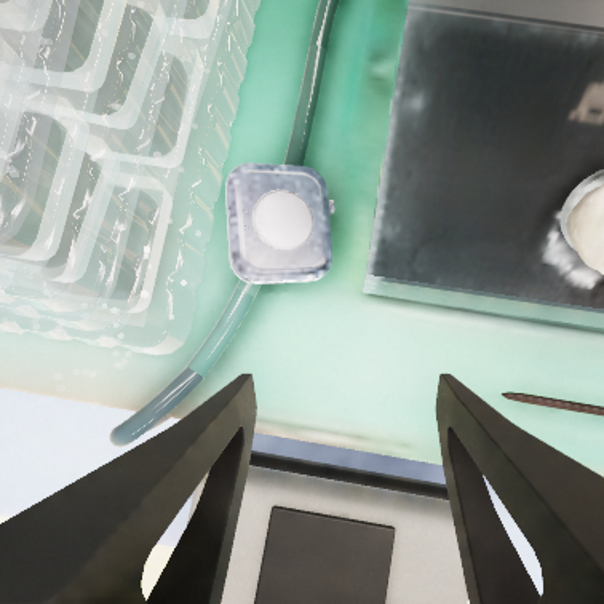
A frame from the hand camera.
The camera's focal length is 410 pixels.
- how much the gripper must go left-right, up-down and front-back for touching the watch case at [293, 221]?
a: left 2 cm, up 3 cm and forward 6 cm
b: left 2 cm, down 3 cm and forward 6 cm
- a
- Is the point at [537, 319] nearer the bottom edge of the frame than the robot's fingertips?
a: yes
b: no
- b
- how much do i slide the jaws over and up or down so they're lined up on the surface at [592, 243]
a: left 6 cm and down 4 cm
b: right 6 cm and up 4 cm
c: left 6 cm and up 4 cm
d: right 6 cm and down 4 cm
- b
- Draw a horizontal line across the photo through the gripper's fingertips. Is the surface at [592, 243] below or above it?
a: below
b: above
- b
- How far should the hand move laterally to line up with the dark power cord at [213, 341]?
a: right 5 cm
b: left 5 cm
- b
